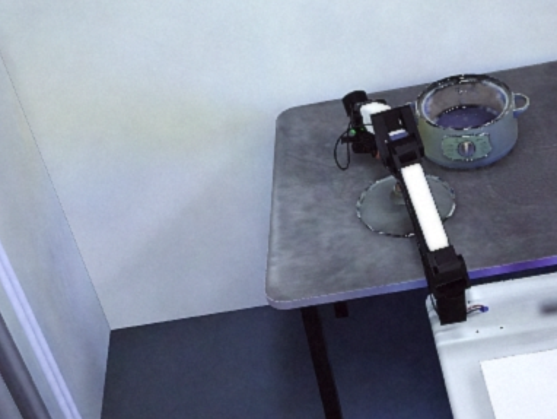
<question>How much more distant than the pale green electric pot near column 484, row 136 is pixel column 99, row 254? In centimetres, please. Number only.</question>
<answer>76</answer>
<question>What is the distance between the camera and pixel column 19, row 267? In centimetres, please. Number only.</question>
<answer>275</answer>
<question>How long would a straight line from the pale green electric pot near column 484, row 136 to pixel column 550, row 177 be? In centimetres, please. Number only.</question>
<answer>19</answer>
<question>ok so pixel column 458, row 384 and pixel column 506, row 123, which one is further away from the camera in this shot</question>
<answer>pixel column 506, row 123</answer>
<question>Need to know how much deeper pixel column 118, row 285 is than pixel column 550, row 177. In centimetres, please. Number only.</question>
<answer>84</answer>
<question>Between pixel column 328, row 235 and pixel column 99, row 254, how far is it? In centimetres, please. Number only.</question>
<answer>103</answer>
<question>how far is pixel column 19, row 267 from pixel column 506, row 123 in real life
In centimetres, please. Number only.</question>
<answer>128</answer>
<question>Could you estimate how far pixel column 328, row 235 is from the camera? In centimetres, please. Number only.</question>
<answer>257</answer>
